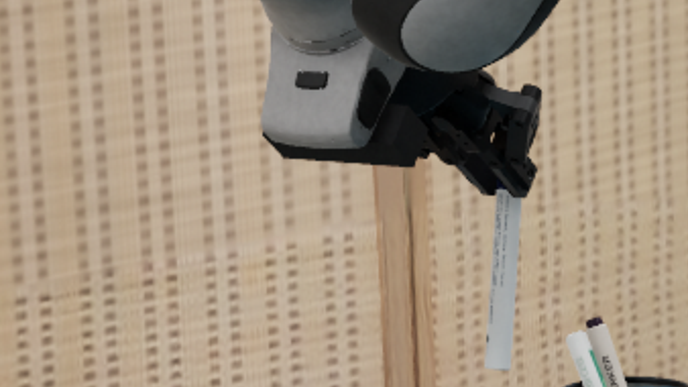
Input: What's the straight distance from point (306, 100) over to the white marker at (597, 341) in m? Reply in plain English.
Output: It's about 0.40 m.
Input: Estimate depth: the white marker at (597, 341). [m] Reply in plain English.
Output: Depth: 2.19 m.
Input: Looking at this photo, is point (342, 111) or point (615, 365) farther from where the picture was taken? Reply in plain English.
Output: point (615, 365)
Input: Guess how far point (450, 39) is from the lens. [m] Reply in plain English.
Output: 1.73 m, roughly.
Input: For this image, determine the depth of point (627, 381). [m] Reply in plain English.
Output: Close to 2.20 m.
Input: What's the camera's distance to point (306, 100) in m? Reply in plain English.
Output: Estimated at 1.87 m.
